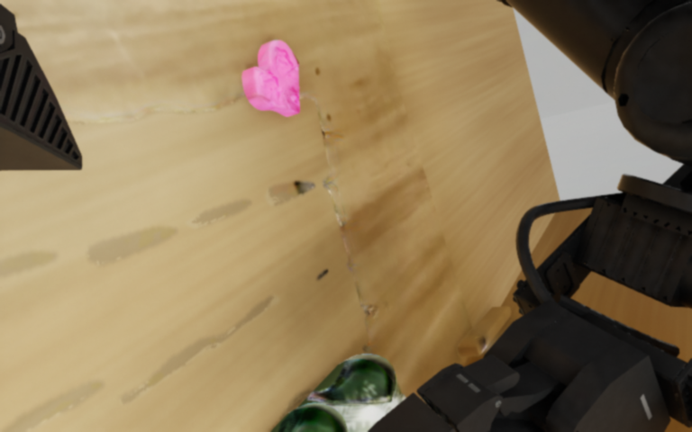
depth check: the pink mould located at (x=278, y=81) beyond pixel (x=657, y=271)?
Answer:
Yes
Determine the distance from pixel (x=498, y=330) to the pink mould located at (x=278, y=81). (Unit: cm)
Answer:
42.3 cm
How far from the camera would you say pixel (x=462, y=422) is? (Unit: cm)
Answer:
23.1 cm
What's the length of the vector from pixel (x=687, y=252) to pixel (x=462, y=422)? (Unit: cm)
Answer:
16.2 cm
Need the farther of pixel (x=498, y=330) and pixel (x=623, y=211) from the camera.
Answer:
Pixel (x=498, y=330)
